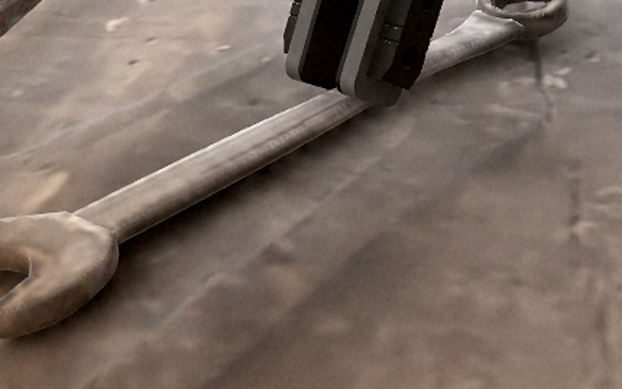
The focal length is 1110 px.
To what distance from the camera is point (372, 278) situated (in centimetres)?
24.4

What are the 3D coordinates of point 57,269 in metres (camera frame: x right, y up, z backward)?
(-0.054, -0.016, -0.239)

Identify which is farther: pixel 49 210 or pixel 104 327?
pixel 49 210

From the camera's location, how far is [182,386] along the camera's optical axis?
0.215 m

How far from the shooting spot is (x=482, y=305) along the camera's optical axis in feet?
0.762

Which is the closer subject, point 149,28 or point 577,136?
point 577,136

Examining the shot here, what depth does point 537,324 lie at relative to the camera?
0.225 m

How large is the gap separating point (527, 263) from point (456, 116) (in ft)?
0.261

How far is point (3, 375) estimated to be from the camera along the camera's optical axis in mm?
222

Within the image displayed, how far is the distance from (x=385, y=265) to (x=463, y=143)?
0.064 meters

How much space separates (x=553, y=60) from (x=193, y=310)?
0.163m

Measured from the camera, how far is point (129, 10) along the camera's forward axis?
1.352ft

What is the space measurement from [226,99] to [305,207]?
7.3 cm

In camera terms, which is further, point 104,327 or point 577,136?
point 577,136

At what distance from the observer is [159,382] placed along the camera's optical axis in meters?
0.217

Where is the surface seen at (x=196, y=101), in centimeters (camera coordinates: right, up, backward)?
(-3.4, 2.8, -33.5)

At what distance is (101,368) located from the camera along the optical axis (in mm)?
222

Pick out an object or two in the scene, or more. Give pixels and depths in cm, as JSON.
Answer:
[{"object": "silver combination wrench", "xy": [74, 258], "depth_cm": 24.3}]
